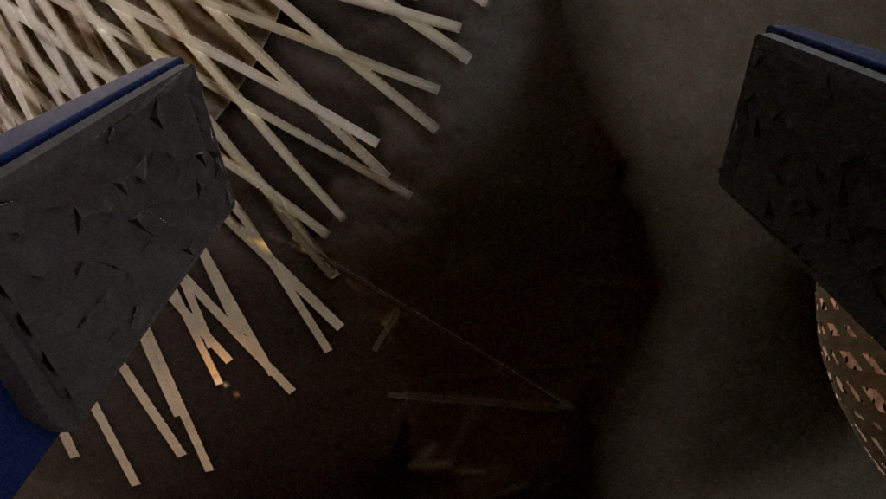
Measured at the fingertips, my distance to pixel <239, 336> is 254 millimetres.
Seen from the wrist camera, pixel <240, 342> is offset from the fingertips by 122 millimetres left.
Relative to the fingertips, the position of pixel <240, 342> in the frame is lower.
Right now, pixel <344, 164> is 182 millimetres from the gripper tips.
